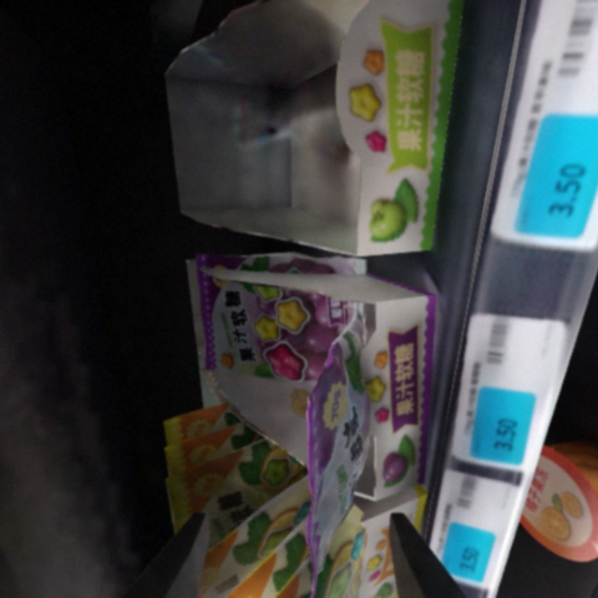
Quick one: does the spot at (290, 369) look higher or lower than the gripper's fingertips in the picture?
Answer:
Higher
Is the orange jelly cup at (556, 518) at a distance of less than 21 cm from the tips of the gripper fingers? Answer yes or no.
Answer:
No
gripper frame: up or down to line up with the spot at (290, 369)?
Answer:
Down
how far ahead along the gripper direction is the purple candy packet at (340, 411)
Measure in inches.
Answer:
1.1 in
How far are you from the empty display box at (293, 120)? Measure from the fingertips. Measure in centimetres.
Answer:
29.4 cm
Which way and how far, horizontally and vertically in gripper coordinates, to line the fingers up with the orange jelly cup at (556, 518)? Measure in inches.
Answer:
Right by 8.0 in / down by 6.0 in
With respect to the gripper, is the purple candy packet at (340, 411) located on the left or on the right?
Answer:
Right
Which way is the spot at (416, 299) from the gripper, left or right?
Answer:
Right
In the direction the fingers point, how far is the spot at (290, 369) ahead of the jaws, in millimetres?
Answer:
135 mm
